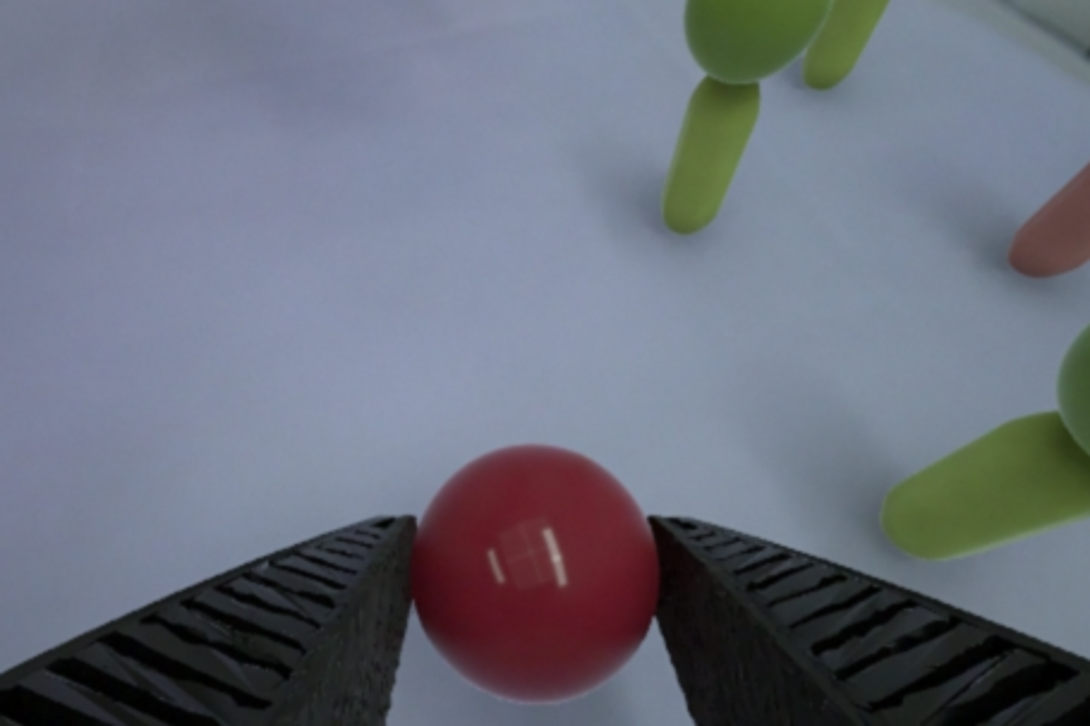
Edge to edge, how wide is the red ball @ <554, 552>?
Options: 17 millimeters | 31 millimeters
31 millimeters
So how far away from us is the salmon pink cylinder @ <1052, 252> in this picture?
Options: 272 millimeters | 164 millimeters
164 millimeters
